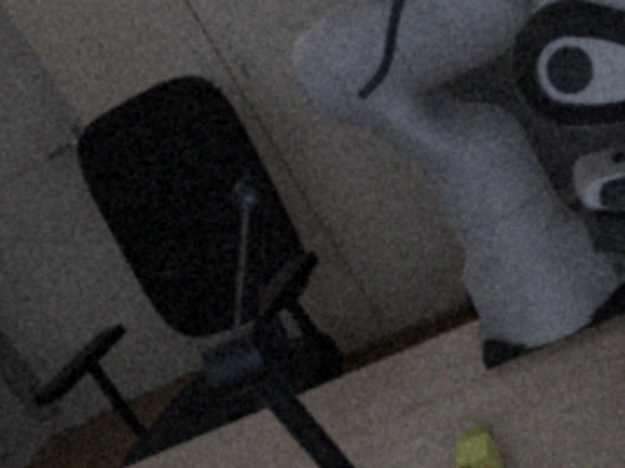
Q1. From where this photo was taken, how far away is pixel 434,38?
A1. The depth is 85.3 centimetres.

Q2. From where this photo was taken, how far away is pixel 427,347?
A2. The depth is 110.6 centimetres.

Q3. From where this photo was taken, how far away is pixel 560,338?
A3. The depth is 93.0 centimetres.

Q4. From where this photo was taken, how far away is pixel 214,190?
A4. The depth is 207.1 centimetres.

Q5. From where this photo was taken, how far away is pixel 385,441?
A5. The depth is 96.1 centimetres.

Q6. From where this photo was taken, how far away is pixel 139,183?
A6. The depth is 216.2 centimetres.

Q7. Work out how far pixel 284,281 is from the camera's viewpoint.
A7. The camera is 181.0 centimetres from pixel 284,281.

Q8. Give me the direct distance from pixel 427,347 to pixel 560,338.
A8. I get 21.2 centimetres.

